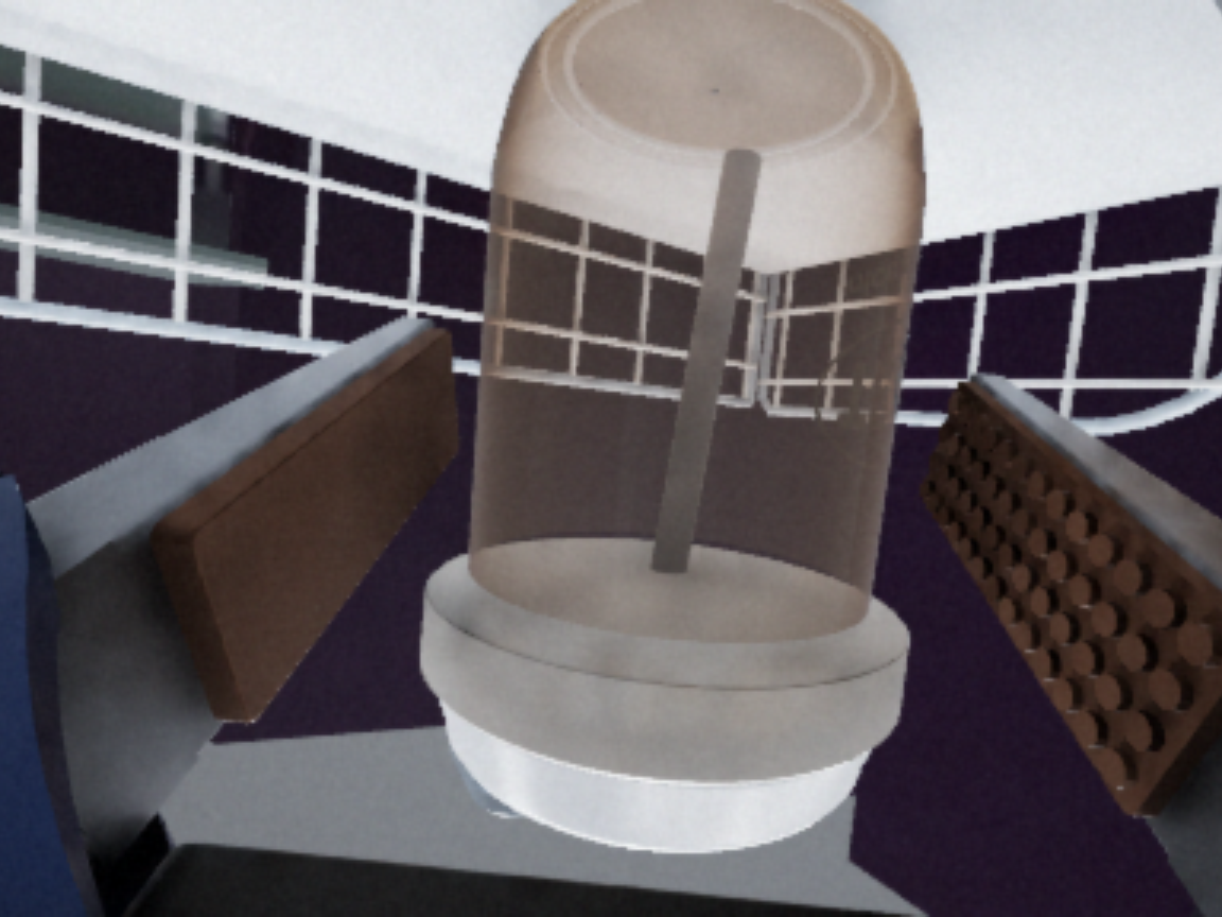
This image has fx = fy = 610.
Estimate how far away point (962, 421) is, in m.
0.085
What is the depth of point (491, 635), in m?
0.079
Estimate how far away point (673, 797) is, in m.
0.073
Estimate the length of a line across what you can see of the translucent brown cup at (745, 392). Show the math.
Actual size ≈ 6.1 cm
Opposite edges: (478, 382), (900, 398)
Apparent size = sqrt((900 - 478)^2 + (398 - 382)^2) = 422 px
